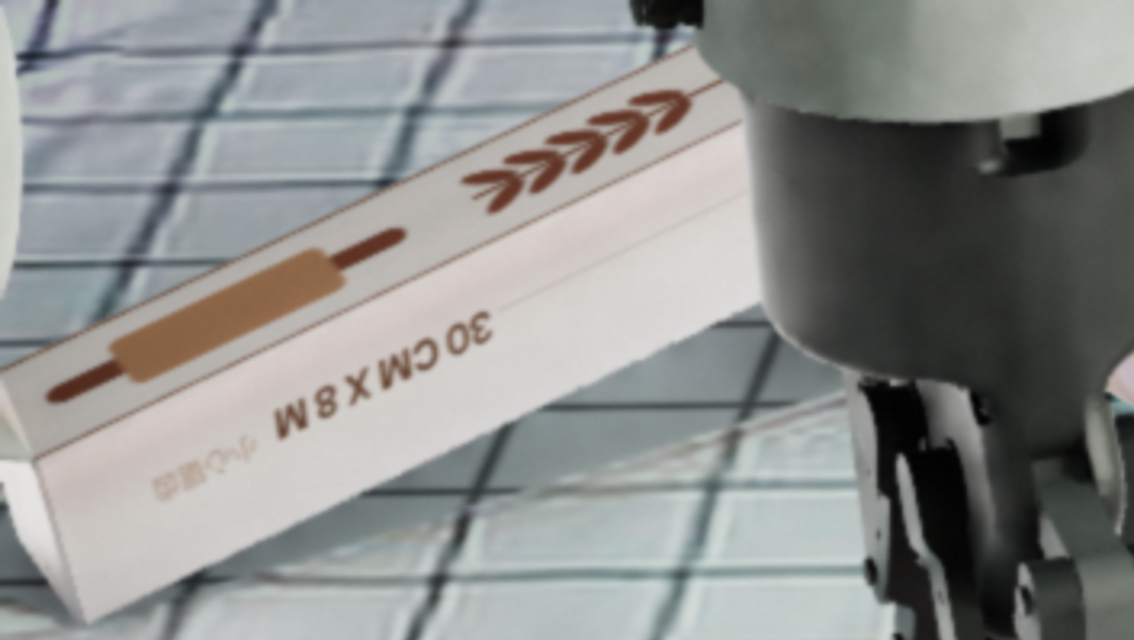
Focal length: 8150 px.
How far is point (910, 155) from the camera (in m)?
1.270
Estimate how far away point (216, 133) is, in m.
1.783
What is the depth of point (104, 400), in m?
1.558
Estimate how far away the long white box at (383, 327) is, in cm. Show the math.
Physical size ≈ 5.5 cm
Opposite edges: (329, 212), (444, 453)
Size in the image = √((444 - 329)² + (453 - 212)²) = 267 px
Distance from the camera = focal length · physical size / size in the image = 8150 · 5.5 / 267 = 167.9 cm
